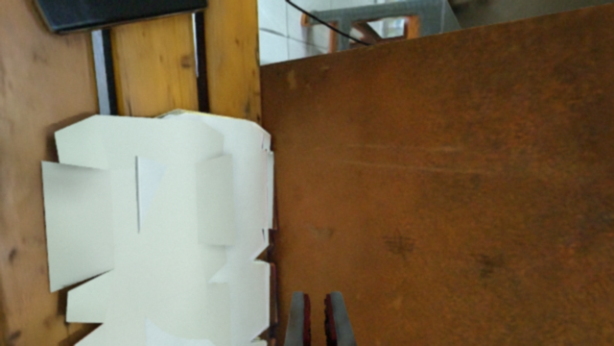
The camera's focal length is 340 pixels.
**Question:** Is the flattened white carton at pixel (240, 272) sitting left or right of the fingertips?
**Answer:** Left, no doubt.

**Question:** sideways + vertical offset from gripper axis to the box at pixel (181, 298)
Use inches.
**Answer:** Go 5.5in left and 3.3in down.

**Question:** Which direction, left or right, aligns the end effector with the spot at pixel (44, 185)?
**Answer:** Easy: left.

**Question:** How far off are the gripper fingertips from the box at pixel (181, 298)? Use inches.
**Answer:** Something like 9.9in.

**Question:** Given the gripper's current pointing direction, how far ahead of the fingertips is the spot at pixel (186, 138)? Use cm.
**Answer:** That'd be 20.2cm.

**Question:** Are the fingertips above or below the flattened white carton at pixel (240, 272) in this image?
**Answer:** The fingertips appear below the flattened white carton at pixel (240, 272) in the image.

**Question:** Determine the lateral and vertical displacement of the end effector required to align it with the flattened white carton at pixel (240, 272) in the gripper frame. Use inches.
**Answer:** You'd move 3.5in left and 3.3in down.

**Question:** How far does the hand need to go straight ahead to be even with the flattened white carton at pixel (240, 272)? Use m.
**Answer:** Approximately 0.262m.

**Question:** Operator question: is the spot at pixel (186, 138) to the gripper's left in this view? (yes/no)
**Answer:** Yes.

